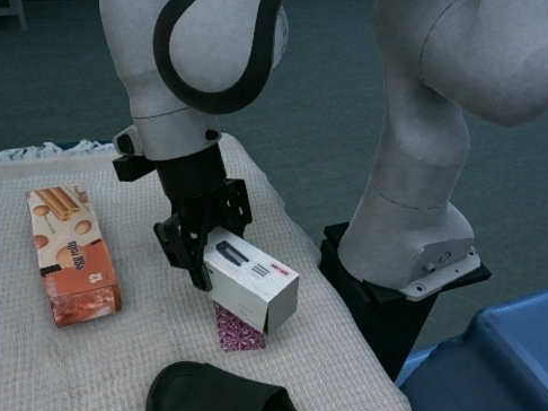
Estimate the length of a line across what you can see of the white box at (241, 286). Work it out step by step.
Real size: about 8.1 cm
Edge pixels: (226, 309), (264, 254)
Apparent size = sqrt((264 - 226)^2 + (309 - 254)^2) = 67 px
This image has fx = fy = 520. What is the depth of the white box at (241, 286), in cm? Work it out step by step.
Depth = focal length * real size / apparent size = 520 * 8.1 / 67 = 62.9 cm
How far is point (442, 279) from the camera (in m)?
0.78
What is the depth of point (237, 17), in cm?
39.6
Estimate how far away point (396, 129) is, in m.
0.64
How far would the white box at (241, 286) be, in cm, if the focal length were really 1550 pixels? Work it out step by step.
Depth = focal length * real size / apparent size = 1550 * 8.1 / 67 = 187.4 cm
